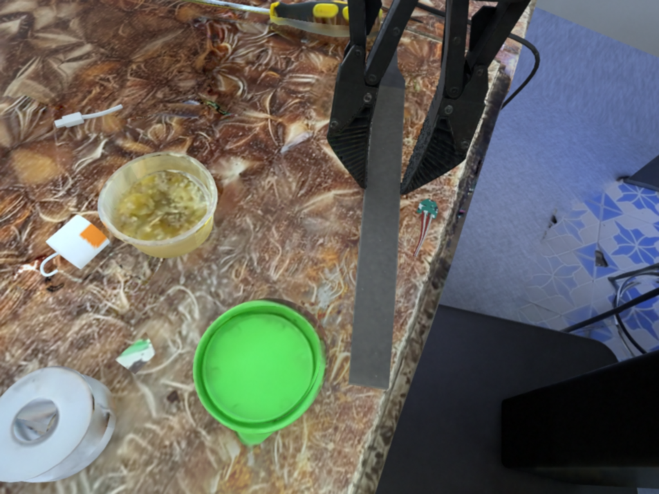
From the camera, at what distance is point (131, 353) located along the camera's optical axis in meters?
0.244

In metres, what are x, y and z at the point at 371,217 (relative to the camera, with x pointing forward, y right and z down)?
(0.272, 0.028, -0.020)

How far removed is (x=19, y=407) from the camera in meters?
0.200

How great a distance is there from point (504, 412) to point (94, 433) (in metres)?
0.957

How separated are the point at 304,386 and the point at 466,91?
191mm

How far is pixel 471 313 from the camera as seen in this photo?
1.084 m

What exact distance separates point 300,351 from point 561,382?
713mm

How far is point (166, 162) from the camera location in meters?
0.281

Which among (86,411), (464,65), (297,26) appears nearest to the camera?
(86,411)

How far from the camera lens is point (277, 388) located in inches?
9.42

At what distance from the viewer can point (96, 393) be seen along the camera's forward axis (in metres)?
0.225

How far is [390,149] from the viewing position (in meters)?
0.304

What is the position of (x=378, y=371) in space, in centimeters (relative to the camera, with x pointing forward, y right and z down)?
(22.3, 2.7, 6.8)

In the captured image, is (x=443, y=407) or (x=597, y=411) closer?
(x=597, y=411)

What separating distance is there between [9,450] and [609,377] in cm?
75.3

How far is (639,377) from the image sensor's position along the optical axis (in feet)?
1.917
